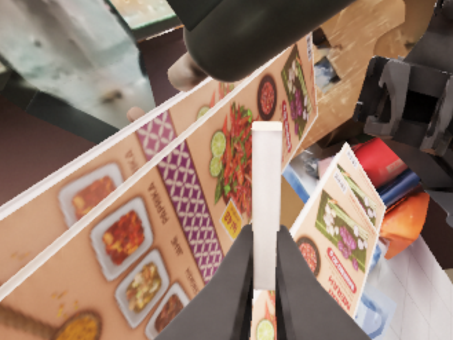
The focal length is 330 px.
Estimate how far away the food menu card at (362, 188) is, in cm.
53.1
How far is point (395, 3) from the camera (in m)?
1.13
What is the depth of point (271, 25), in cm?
13.4
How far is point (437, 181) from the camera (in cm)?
47.1
